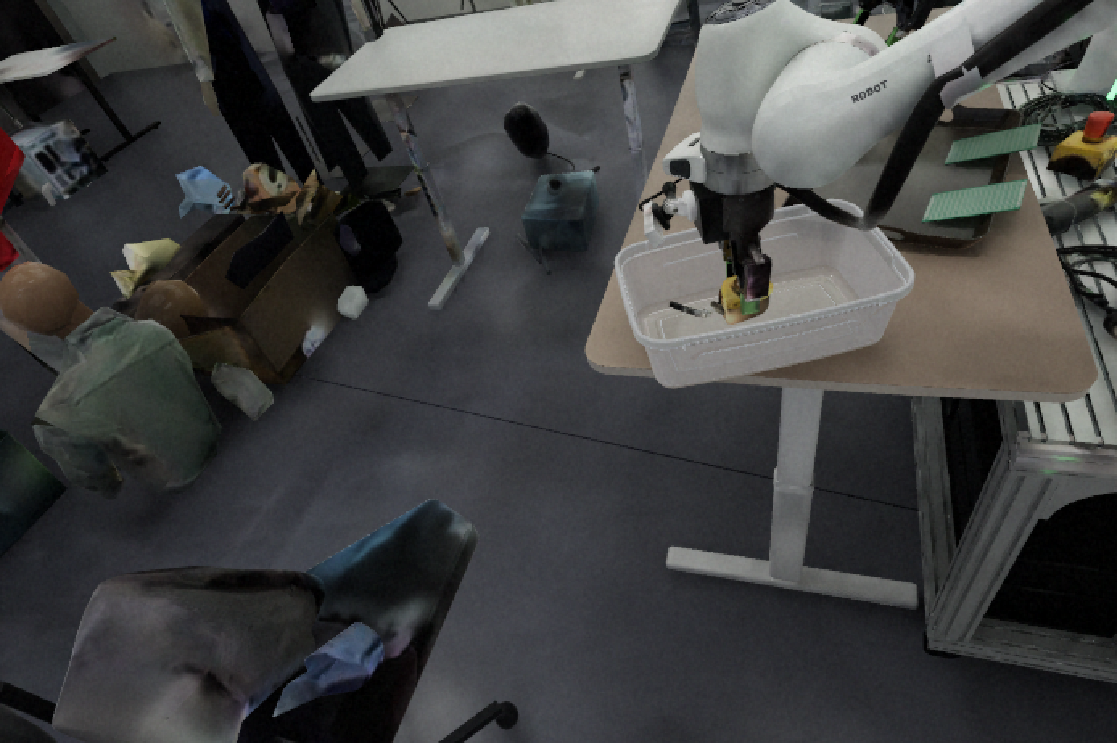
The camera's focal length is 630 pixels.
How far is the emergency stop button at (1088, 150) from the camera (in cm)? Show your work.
Physical span ≈ 9.0 cm
Endpoints: (1072, 133), (1107, 170)
Span in pixels = sqrt((1107 - 1072)^2 + (170 - 133)^2) = 51 px
Depth = focal length * physical span / span in pixels = 630 * 9.0 / 51 = 111.2 cm
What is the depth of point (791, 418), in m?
1.084
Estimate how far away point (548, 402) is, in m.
2.101
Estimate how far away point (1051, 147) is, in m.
1.238
